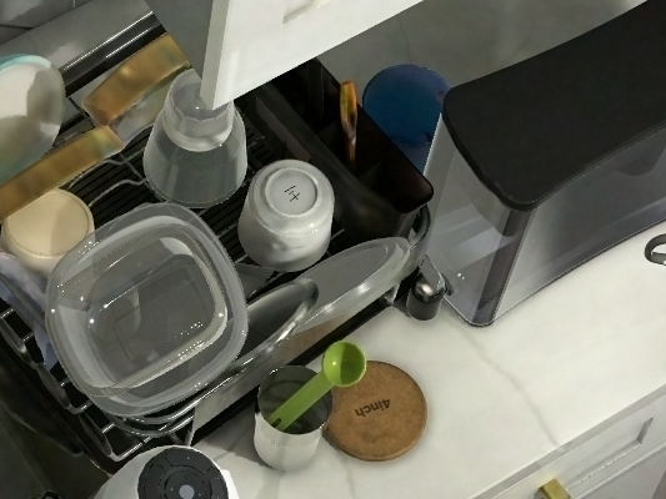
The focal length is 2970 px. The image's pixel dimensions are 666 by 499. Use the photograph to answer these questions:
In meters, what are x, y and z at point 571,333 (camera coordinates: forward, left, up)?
(2.816, -0.226, -0.080)

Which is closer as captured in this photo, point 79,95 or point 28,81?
point 28,81

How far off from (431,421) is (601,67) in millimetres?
370

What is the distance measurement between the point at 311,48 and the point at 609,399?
0.523 meters

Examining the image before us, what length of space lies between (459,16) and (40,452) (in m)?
0.599

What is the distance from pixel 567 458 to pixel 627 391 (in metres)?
0.098

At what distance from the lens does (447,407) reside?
276.7cm

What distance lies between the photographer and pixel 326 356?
2657mm

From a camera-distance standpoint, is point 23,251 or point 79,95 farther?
point 79,95

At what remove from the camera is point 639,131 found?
2.624m

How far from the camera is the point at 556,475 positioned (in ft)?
9.422

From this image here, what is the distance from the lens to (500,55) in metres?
2.949

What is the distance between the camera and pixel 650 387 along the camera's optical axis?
2.800 metres

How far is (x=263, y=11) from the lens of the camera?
92.77 inches

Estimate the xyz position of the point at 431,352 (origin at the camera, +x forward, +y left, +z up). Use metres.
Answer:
(2.791, -0.093, -0.097)

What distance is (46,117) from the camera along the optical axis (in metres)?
2.743

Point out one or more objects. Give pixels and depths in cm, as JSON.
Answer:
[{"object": "green measuring spoon", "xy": [349, 372], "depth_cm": 266.1}, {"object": "clear lunchbox", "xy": [119, 331], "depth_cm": 262.4}, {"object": "large clear dispenser", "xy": [561, 237], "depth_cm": 272.8}, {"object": "orange handled utensil", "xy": [345, 92], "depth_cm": 267.3}]

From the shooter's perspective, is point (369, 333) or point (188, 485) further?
point (369, 333)
